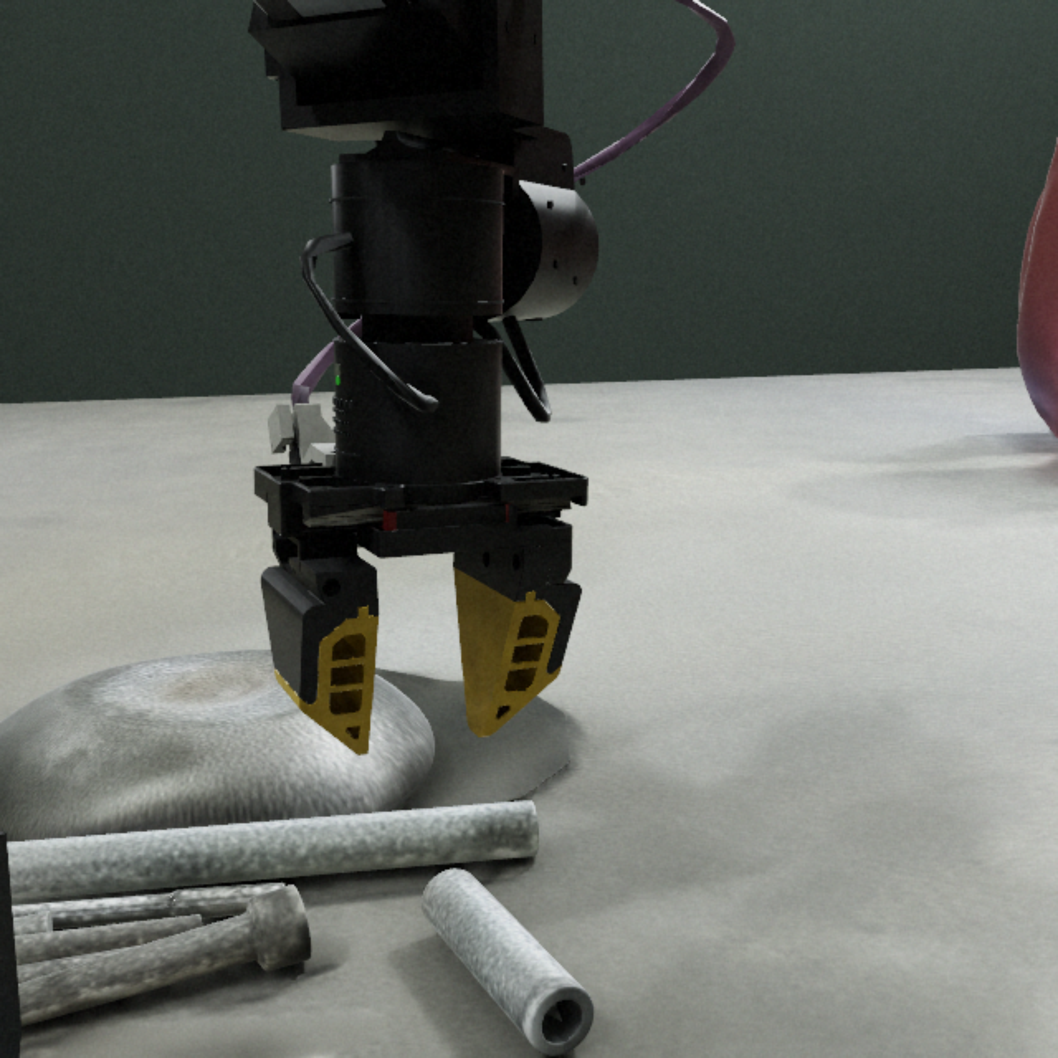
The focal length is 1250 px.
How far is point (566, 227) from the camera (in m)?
0.465
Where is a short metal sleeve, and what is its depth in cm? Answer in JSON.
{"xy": [445, 901], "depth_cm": 46.5}
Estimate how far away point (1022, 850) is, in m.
0.545
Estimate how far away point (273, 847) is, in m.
0.516
